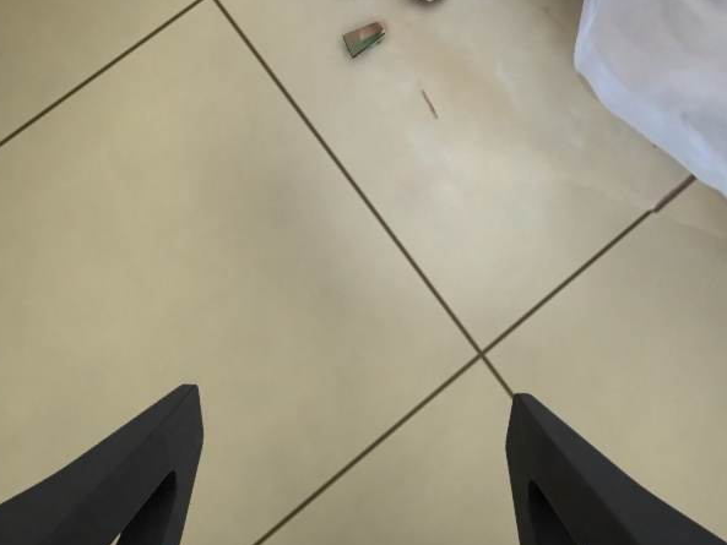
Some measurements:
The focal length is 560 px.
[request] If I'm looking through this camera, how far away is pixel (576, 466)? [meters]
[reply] Somewhere near 0.079 meters.
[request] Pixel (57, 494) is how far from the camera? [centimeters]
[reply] Roughly 6.9 centimeters.
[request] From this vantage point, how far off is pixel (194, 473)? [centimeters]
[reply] Estimated at 10.8 centimeters.
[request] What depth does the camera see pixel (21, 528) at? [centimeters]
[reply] The depth is 6.3 centimeters.
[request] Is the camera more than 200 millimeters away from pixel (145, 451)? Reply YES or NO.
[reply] NO
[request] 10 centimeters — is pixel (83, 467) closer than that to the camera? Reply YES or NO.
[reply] YES
